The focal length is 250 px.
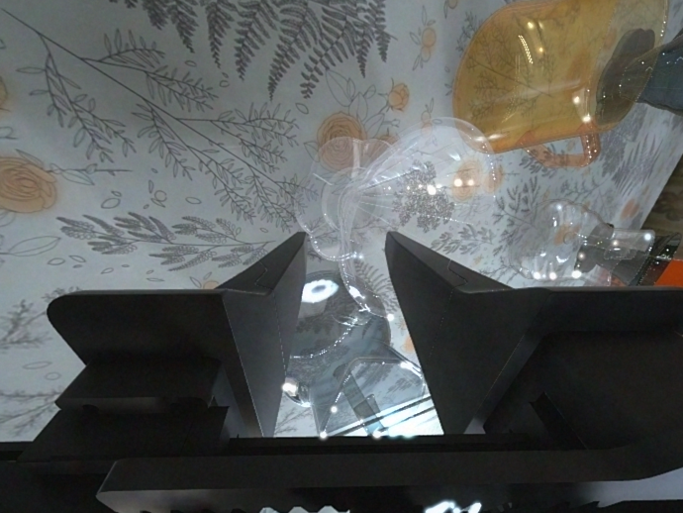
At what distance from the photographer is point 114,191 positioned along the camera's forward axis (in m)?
0.124

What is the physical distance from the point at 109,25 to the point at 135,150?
0.053m

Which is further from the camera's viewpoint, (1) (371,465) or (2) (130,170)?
(2) (130,170)

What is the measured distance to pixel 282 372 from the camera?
0.251ft

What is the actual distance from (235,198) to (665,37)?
55.9 cm

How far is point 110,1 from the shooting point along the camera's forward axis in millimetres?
99

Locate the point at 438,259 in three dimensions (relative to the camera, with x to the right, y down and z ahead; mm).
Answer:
(30, 1, 80)

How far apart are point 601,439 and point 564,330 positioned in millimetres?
15

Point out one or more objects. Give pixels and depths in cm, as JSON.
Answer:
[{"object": "amber glass carafe", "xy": [519, 87], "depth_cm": 16.0}, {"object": "clear glass vessel", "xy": [597, 251], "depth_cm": 27.1}]

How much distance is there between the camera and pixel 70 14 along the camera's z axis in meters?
0.095

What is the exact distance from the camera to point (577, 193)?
1.215 feet

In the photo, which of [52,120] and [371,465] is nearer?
[371,465]

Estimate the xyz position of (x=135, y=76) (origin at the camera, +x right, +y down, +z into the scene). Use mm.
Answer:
(-102, -89, 112)

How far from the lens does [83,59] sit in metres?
0.102

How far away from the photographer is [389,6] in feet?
0.507

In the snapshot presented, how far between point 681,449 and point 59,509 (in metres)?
0.079

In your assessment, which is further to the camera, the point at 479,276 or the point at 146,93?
the point at 146,93

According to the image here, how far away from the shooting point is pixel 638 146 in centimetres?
40.5
